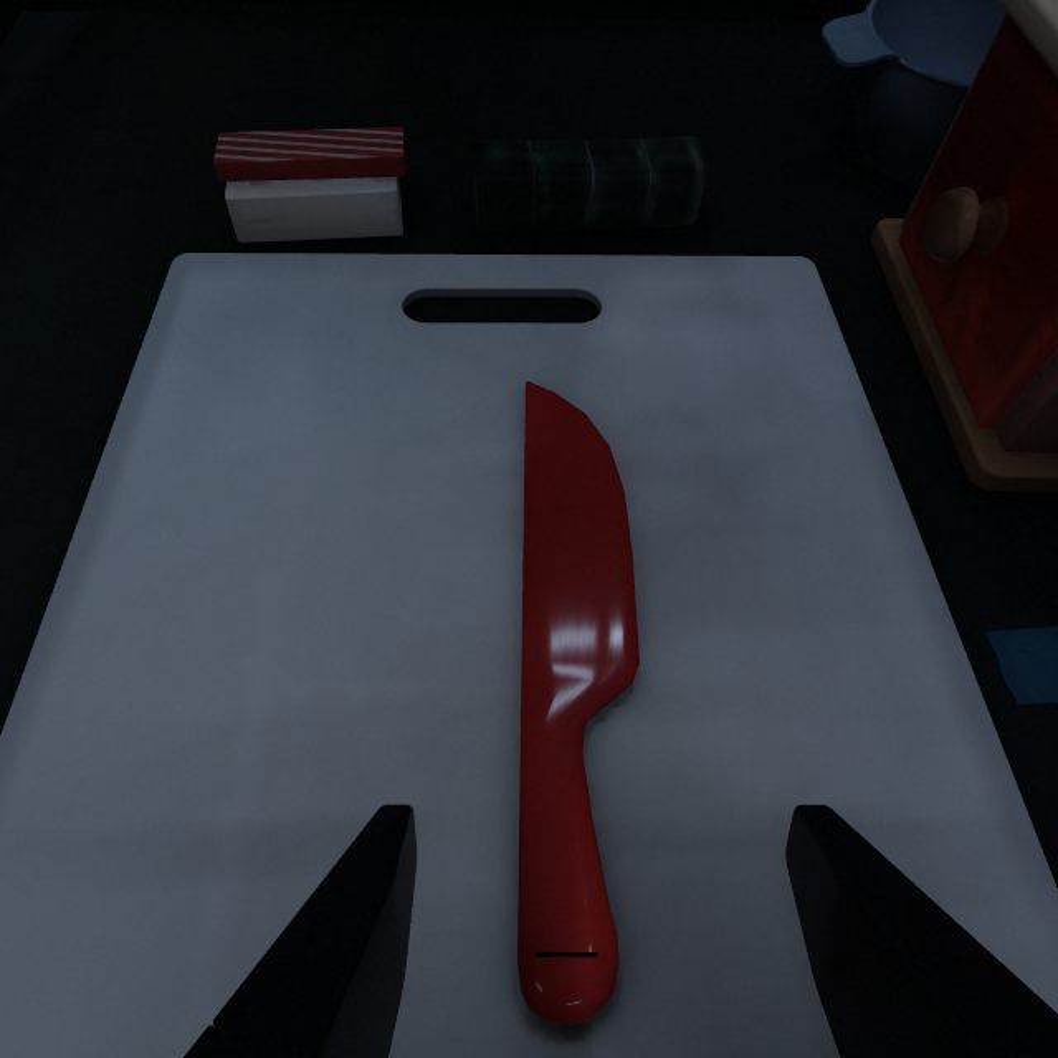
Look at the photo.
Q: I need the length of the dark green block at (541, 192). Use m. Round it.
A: 0.10 m
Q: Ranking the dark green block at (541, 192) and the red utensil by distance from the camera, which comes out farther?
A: The dark green block
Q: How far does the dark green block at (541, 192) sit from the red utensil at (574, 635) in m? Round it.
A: 0.20 m
